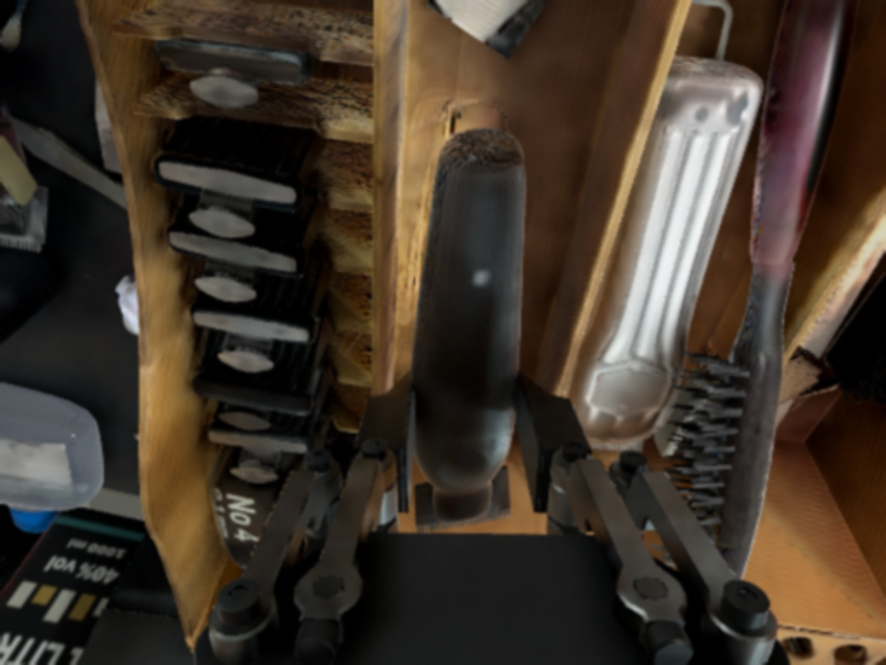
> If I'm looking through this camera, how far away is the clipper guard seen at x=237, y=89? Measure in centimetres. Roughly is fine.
17
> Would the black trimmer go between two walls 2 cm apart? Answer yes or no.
no
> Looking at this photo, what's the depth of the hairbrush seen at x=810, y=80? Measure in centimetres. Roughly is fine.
17
